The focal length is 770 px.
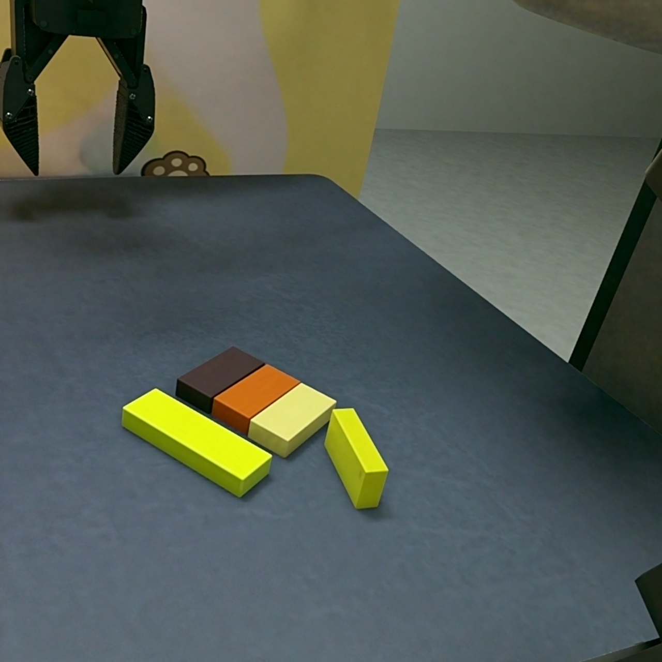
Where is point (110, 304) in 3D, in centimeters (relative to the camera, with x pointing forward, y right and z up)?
(58.0, -16.6, 2.0)

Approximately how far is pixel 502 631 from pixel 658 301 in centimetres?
33.9

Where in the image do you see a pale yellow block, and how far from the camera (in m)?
[294,426], 0.473 m

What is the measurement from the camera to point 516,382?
0.598 meters

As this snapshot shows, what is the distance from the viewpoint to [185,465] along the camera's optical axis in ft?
1.458

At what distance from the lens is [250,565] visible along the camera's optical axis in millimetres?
391

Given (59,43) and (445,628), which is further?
(59,43)

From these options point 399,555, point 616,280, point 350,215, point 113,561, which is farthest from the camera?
point 350,215

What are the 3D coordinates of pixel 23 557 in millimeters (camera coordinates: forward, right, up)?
(368, -147, -108)

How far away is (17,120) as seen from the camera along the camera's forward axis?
1.972 feet

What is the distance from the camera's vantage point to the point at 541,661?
375 millimetres

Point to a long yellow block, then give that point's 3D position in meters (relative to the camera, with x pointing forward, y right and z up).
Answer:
(189, 438), at (0.443, -0.082, -0.062)

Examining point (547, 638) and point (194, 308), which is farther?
point (194, 308)

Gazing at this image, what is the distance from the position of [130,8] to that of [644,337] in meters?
0.483

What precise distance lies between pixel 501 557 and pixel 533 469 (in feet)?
0.303

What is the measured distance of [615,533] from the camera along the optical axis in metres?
0.467

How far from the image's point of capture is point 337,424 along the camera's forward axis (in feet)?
1.521

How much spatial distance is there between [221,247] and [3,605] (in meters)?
0.412

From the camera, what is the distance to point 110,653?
0.334 metres
